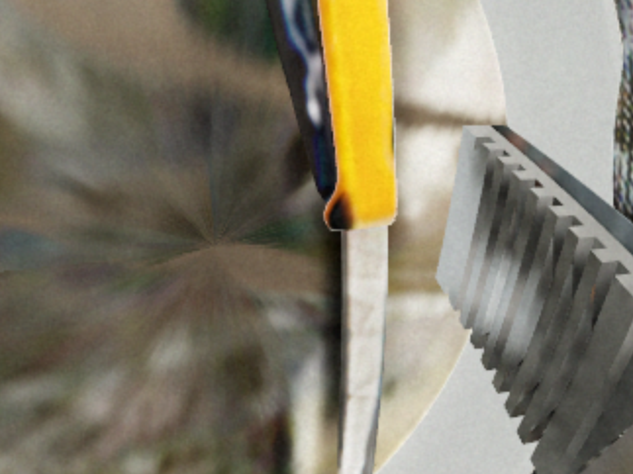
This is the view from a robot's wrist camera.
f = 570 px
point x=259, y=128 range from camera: 12.3 cm.
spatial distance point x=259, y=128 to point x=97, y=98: 3.7 cm.
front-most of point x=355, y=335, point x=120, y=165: Point x=120, y=165.
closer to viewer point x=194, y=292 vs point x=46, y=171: Point x=46, y=171.
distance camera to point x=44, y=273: 10.1 cm.
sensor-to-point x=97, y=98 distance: 9.9 cm.
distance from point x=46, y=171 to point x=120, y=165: 1.5 cm.
